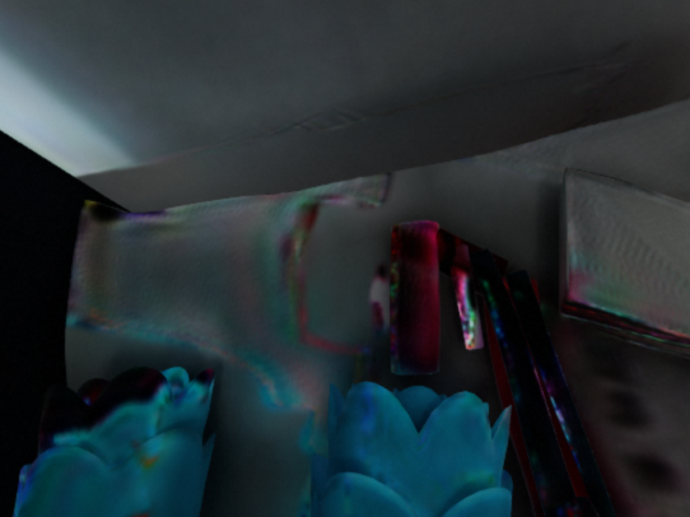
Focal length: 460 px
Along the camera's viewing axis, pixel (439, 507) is 4 inches out.
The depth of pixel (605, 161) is 6 inches.
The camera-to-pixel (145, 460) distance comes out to 6 inches.
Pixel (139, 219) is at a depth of 9 inches.
